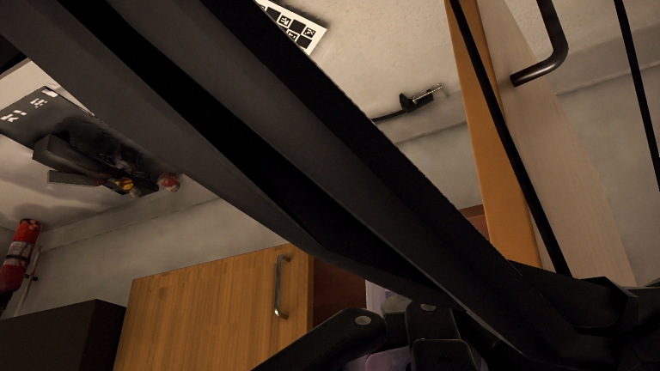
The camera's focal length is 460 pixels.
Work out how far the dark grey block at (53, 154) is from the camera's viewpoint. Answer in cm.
Close to 122.5 cm.

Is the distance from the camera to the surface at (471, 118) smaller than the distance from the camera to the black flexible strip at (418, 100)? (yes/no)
yes

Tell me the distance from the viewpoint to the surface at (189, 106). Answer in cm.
2.5 cm, roughly.

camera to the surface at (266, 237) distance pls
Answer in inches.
52.8 in from the camera.

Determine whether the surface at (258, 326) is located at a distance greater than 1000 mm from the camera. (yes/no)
no

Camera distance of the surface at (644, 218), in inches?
The camera is 34.6 in from the surface at (644, 218).

